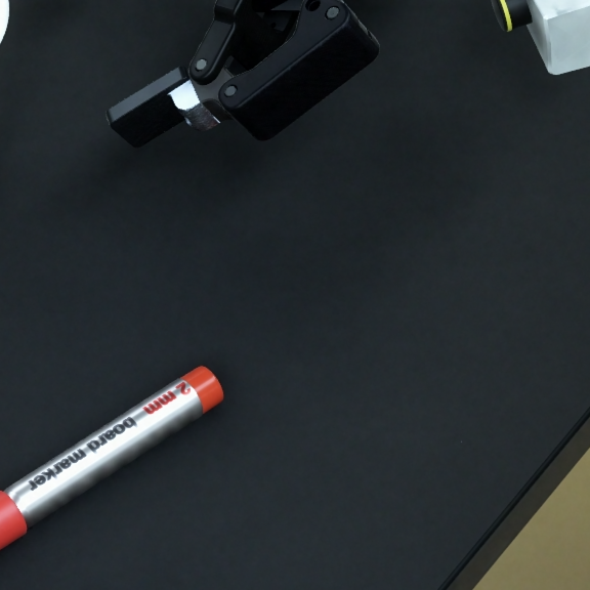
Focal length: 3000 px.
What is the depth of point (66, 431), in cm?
115.0
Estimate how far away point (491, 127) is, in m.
1.239
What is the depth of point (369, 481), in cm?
113.5
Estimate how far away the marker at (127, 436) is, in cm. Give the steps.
Physical size ≈ 9.4 cm
Opposite edges: (18, 507), (217, 378)
Size in the image = √((217 − 18)² + (507 − 378)²) = 237 px
Distance from the camera = focal length × physical size / size in the image = 3000 × 9.4 / 237 = 119.0 cm
